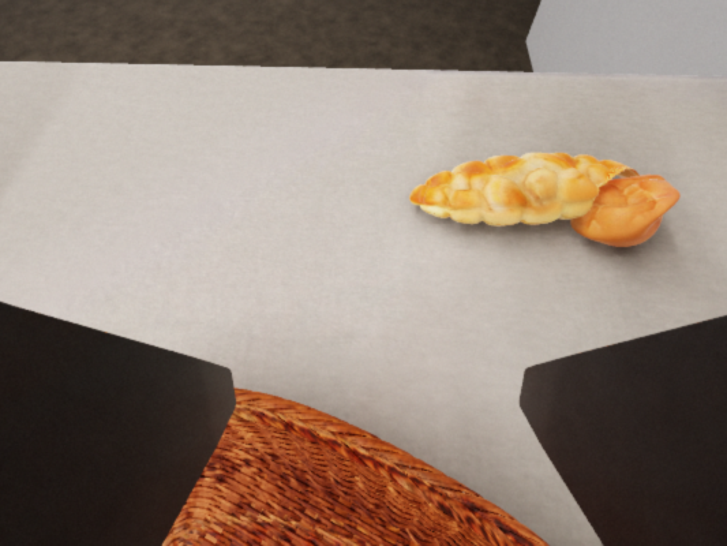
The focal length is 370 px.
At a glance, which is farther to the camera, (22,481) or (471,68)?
(471,68)

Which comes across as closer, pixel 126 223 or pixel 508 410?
pixel 508 410

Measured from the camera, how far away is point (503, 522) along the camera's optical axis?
0.181 meters

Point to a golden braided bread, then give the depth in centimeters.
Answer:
(473,201), 30.3 centimeters

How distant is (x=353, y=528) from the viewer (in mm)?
222

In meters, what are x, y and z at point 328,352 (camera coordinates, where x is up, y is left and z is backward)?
(-0.061, 0.027, -0.278)

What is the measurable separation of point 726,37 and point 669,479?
1.094m

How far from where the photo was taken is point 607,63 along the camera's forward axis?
1.114m

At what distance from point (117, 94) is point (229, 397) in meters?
0.459

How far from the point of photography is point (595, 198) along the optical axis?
0.312 meters

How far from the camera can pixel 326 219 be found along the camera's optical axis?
0.333 meters

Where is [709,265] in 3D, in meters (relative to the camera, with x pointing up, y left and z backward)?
(0.006, -0.298, -0.310)

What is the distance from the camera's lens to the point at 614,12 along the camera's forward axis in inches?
42.94

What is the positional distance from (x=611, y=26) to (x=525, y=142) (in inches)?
44.00

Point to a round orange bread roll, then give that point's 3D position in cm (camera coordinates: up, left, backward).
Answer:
[618,199], at (6.1, -21.2, -30.1)

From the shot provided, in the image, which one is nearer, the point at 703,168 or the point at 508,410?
the point at 508,410

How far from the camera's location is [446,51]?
5.668 ft

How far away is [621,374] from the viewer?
5.8cm

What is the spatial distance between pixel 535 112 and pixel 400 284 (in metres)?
0.259
